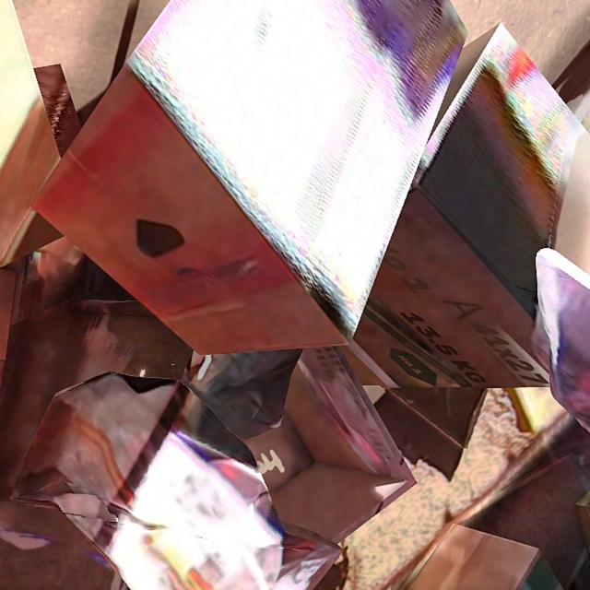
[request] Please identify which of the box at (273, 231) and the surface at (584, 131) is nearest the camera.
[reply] box at (273, 231)
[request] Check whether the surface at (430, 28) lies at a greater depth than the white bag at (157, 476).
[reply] no
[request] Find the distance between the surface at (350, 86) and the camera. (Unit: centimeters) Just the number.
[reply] 53.8
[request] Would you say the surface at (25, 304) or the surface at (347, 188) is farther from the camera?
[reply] surface at (25, 304)
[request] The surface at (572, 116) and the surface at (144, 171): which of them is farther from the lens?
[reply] surface at (572, 116)
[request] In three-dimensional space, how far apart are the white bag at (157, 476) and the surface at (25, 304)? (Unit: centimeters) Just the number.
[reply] 31.3
